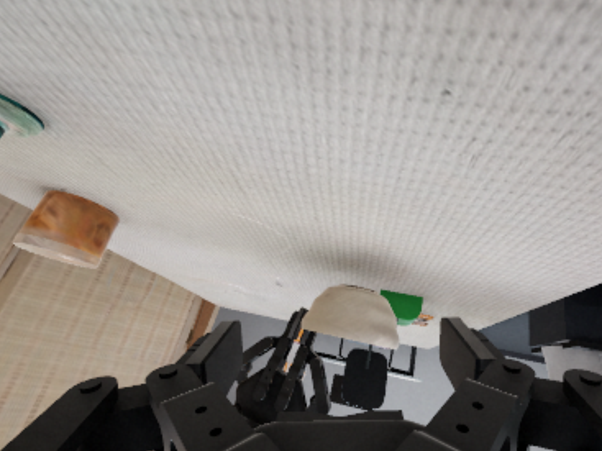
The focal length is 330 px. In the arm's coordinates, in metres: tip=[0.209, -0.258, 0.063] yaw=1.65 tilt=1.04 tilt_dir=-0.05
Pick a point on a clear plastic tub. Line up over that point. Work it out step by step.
Clear plastic tub: at (95, 230)
Spot straight below the gripper: (379, 140)
Offset right in the picture ≈ -0.315 m
Offset up in the picture ≈ -0.203 m
Picture right, in the arm's axes = (cos(yaw), sin(yaw)) = (cos(1.65), sin(1.65)) = (-0.079, 0.997)
Picture up, in the arm's axes = (-sin(yaw), cos(yaw)) = (-0.997, -0.079)
Move = offset right × picture right + offset up × picture up = -0.315 × (-0.079, 0.997) + (-0.203) × (-0.997, -0.079) = (0.227, -0.298) m
Target = tip + move = (0.209, -0.258) + (0.227, -0.298) = (0.436, -0.556) m
Distance to move = √(0.227² + (-0.298)²) = 0.375 m
Lined up already (within 0.02 m)? 0.375 ≥ 0.02, so no
